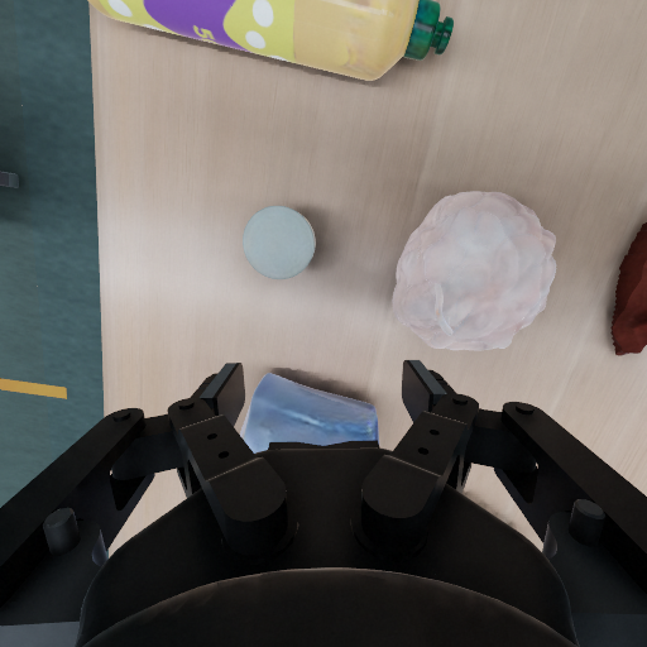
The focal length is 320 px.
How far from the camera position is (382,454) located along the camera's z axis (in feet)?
0.273

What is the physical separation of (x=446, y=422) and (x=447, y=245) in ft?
0.515

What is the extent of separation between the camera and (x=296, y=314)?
29.5 cm

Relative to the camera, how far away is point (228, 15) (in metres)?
0.191

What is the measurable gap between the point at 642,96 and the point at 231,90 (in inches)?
12.44

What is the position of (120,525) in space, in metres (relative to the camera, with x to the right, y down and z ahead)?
(-0.057, 0.057, 0.089)

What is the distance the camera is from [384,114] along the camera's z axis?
248 mm

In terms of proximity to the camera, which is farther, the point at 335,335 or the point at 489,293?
the point at 335,335

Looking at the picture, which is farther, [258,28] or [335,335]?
[335,335]

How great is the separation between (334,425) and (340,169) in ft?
0.687

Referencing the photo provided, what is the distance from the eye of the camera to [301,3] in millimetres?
181

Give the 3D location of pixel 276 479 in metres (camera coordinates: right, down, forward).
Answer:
(-0.010, 0.031, 0.063)

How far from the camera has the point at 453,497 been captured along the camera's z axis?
0.069m

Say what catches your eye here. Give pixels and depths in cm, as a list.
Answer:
- bath puff (468, 241): 20.8 cm

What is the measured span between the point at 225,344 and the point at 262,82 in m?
0.220

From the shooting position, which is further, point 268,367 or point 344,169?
point 268,367

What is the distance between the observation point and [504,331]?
8.86 inches

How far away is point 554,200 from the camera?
0.264m
